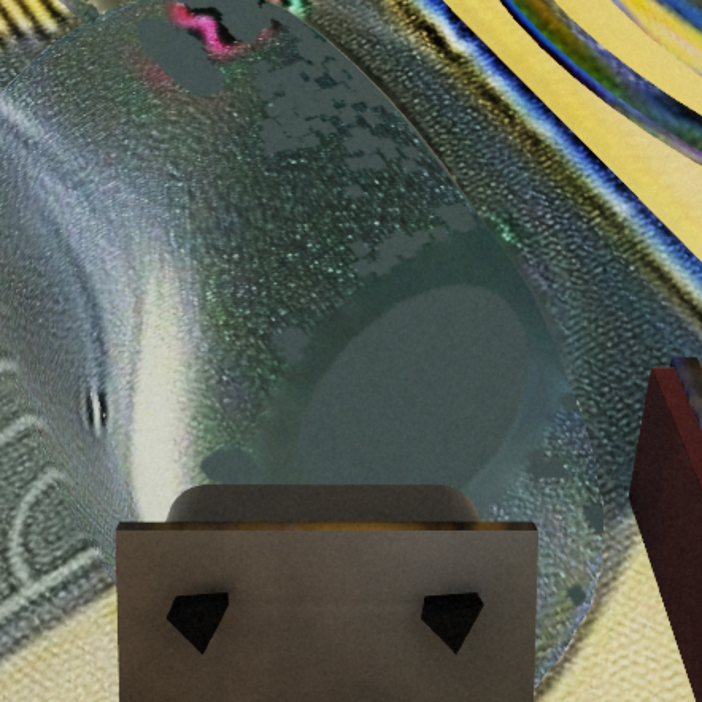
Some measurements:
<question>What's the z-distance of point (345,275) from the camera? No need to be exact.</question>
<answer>About 19 centimeters.</answer>
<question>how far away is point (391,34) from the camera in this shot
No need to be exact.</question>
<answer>About 23 centimeters.</answer>
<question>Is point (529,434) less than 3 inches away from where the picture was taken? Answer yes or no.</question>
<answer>No.</answer>
